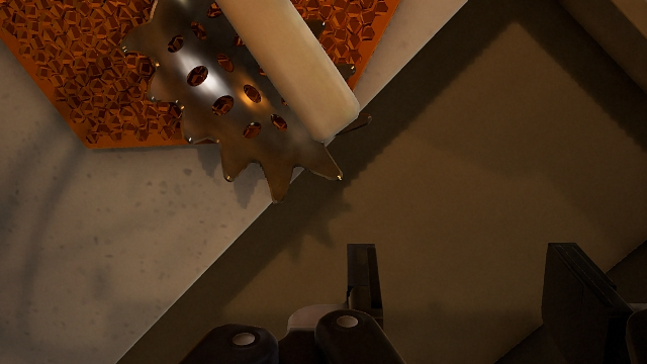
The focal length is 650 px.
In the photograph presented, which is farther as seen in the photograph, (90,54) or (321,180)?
(321,180)

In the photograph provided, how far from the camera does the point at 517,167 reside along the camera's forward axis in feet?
1.50

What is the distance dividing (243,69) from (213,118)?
24 mm

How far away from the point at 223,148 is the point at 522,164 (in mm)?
285

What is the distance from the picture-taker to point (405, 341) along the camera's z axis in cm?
50.7

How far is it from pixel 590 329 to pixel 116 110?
0.639ft

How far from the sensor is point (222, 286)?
0.50 metres

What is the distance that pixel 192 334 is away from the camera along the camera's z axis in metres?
0.52

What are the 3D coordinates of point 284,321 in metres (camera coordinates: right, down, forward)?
(-0.030, 0.108, 0.506)

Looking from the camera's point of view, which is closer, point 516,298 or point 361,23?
point 361,23

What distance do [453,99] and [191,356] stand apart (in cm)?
36.2

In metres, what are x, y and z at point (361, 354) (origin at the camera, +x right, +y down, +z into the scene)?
(0.006, 0.029, 0.109)

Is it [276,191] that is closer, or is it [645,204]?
[276,191]

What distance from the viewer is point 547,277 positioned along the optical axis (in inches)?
6.37

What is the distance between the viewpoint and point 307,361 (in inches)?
4.62

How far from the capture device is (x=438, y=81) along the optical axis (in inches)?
17.31

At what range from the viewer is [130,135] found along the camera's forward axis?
260 mm
